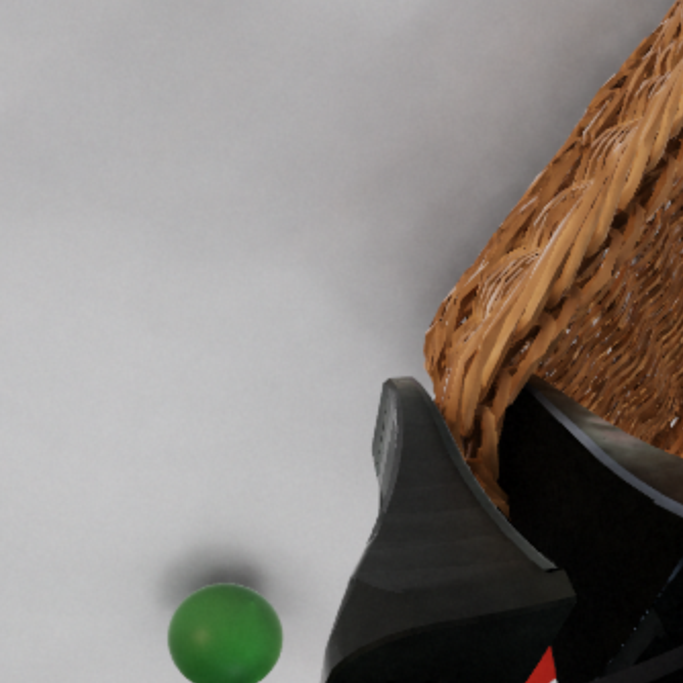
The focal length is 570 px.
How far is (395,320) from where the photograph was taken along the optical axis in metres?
0.195

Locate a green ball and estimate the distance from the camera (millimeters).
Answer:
[223,630], 182 millimeters

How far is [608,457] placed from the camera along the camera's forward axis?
8.8 centimetres

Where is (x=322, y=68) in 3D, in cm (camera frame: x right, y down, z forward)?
(-0.3, -7.9, 15.4)

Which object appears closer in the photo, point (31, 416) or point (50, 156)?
point (50, 156)

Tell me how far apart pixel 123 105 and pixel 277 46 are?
4.7 centimetres

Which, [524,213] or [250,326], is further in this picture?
[250,326]

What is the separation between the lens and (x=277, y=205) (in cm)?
16.5

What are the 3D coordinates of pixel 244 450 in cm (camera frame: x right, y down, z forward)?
(-3.3, 3.8, 19.4)

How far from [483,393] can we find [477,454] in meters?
0.017

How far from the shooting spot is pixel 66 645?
0.206 meters

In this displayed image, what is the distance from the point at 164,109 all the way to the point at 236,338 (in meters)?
0.073

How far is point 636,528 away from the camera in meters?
0.075

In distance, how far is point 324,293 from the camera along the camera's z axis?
18.2 centimetres

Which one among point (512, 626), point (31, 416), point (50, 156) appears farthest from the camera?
point (31, 416)

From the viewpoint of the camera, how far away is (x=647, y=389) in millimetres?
207

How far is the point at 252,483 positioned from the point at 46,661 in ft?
0.440

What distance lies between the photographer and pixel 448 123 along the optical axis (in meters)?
0.175
